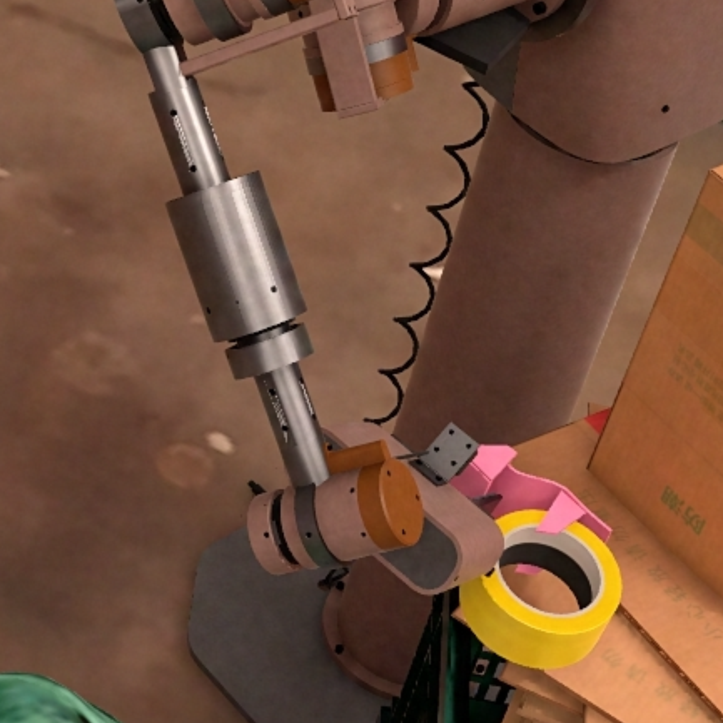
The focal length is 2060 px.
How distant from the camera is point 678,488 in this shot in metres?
1.582

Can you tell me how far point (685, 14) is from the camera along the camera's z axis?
5.643ft

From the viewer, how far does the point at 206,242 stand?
1197 mm

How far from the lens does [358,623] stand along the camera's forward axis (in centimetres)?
238.3

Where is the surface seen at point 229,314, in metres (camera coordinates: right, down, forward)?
(-0.077, -0.027, 1.202)

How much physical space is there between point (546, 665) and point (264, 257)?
42.0 centimetres

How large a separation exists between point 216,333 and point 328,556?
14.8 centimetres

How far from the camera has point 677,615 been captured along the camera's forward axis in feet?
5.124

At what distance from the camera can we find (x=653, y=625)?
154.9 centimetres

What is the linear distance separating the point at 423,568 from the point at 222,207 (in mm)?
308

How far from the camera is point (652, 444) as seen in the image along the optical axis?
62.63 inches

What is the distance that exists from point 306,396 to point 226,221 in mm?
117

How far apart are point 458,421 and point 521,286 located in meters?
0.197

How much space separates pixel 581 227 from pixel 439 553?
25.42 inches

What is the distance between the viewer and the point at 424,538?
1362 millimetres

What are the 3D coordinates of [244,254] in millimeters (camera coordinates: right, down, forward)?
(-68, -62, 1196)

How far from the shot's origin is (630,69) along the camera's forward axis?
1.737m

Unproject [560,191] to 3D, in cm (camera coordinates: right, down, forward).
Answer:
(18.3, -15.7, 190.7)
